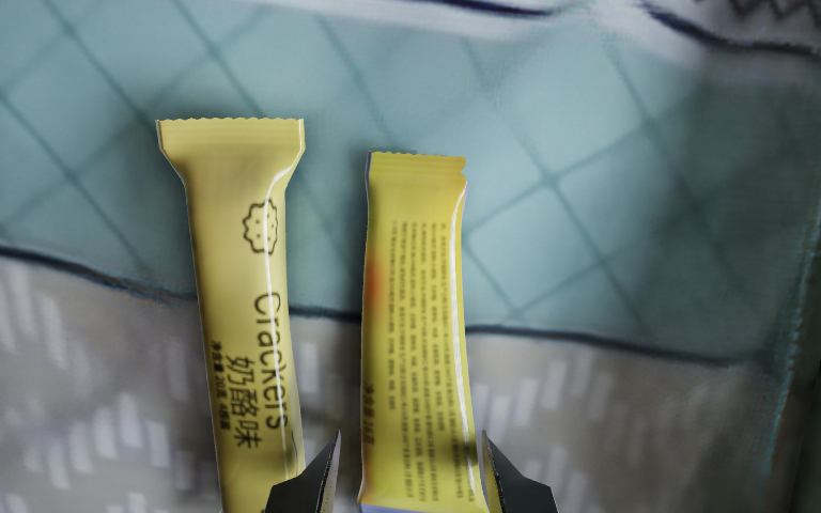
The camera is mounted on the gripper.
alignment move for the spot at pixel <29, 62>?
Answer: Adjust 9.2 centimeters to the left and 9.8 centimeters up.
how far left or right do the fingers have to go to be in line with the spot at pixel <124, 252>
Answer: About 7.5 centimeters to the left.
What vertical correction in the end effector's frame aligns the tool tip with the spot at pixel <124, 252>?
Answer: For the arm to point straight at the spot at pixel <124, 252>, its up/down shift in the end effector's frame is 5.0 centimeters up.
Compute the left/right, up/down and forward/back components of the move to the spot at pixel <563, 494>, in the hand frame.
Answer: Travel 4.4 centimeters to the right, 2.2 centimeters down and 0.6 centimeters forward.
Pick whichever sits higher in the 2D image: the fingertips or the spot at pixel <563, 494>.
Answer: The fingertips are higher in the 2D image.
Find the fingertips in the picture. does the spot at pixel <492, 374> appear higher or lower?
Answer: In the picture, the spot at pixel <492, 374> appears higher than the fingertips.
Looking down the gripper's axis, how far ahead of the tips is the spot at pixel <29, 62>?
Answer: Still 1.0 centimeters.
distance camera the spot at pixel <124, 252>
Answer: Maybe 18.4 centimeters.
